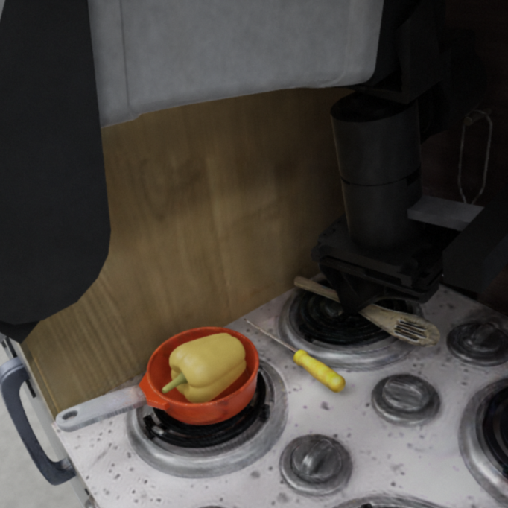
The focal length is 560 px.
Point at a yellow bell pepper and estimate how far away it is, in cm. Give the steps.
Pixel: (220, 368)
Edge pixels: (172, 380), (244, 356)
Span in pixels = √((244 - 172)² + (380 - 356)²) = 76 px
True span ≈ 6.2 cm
Distance = focal length · true span / span in pixels = 560 · 6.2 / 76 = 45.7 cm
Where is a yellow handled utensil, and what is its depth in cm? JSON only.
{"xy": [316, 368], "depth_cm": 47.2}
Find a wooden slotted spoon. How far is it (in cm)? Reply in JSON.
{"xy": [387, 323], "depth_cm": 49.3}
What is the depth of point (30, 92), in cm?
18.1
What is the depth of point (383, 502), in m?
0.37
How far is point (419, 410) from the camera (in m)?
0.43
